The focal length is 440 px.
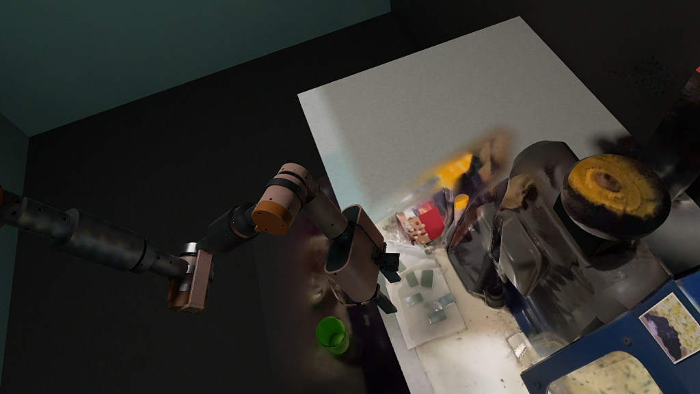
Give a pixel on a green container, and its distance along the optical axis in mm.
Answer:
(334, 330), 1348 mm

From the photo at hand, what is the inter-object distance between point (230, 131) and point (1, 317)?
1257 mm

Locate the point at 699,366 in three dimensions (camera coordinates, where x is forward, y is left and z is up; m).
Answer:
(0.420, -0.333, -0.162)

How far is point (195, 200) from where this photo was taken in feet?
6.731

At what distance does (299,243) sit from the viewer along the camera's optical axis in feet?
5.131

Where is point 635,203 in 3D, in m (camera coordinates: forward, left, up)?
(0.608, -0.394, -0.009)

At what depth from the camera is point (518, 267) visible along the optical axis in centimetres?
72.5

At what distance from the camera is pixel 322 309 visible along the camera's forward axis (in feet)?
4.674

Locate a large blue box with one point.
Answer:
[684,377]

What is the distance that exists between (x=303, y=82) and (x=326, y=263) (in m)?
1.833

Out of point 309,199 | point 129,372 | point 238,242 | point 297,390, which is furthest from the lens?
point 129,372

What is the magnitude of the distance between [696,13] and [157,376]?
1.870 m

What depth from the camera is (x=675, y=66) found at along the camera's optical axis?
0.853 m

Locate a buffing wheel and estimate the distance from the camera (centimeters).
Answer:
(610, 193), 62.4 centimeters

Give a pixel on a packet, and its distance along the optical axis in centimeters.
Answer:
(428, 211), 92.5 centimeters

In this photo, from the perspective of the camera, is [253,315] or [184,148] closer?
[253,315]

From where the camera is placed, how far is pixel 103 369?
66.55 inches

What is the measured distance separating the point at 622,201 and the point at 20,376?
212.1cm

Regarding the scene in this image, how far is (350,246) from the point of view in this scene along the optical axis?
686mm

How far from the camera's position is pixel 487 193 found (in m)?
0.931

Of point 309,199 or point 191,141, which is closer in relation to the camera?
point 309,199
